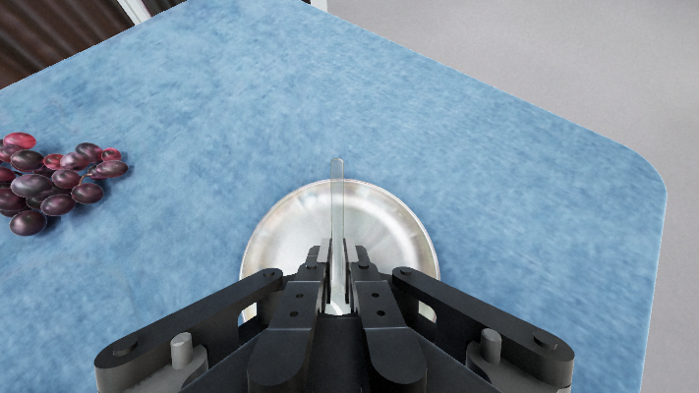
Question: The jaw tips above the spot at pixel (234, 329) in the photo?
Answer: Yes.

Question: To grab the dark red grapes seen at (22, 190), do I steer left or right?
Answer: Left.

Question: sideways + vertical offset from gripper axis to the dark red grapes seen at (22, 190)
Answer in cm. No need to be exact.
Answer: Left: 23 cm and up: 4 cm.

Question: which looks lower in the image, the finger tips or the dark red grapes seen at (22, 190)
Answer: The finger tips.

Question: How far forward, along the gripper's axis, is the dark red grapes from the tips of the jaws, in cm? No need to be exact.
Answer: 3 cm.

